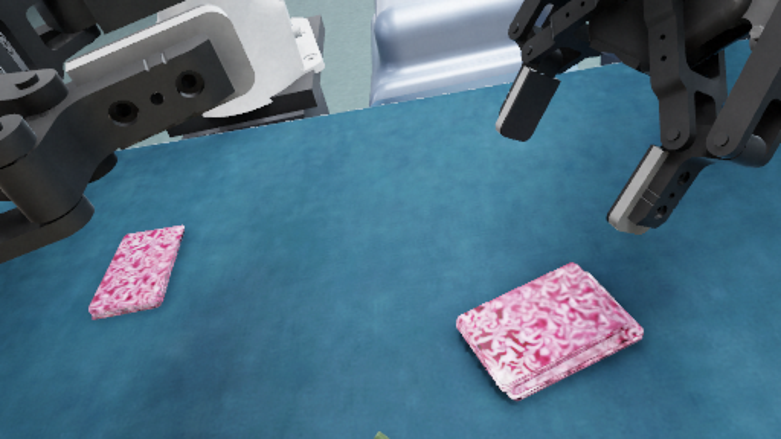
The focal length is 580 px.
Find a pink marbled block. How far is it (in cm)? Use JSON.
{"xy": [545, 307], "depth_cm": 35.8}
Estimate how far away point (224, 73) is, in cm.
13.7
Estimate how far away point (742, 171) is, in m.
0.424
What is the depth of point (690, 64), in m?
0.240
